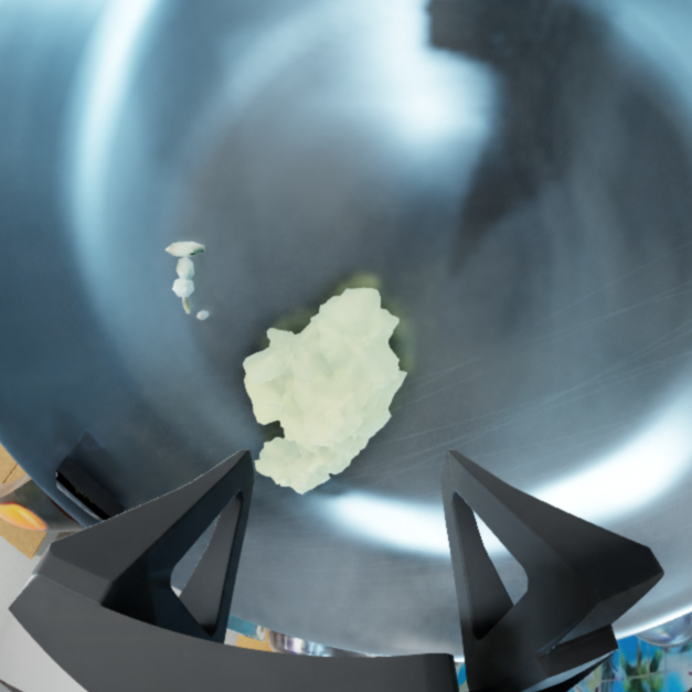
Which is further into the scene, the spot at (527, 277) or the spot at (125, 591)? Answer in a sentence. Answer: Of the spot at (527, 277) and the spot at (125, 591), the camera is farther from the spot at (527, 277).
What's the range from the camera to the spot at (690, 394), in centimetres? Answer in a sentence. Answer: The spot at (690, 394) lies at roughly 9 cm from the camera.
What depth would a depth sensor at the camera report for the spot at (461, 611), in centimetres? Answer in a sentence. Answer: The spot at (461, 611) appears at a camera distance of 8 cm.
